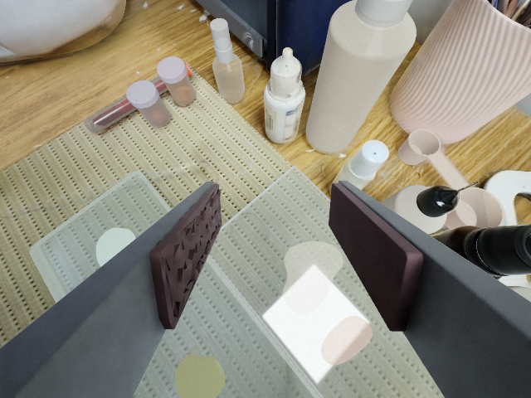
[request] what depth is the small translucent jar at (140,94) at
Report lengths in mm.
[reply] 179
[request] Planning a pinch grasp on the small translucent jar at (140,94): how wide is it in mm?
[reply] 23
[request] closer one? the translucent spray bottle at (230,71) / the tall beige squeeze bottle at (354,84)
[reply] tall beige squeeze bottle
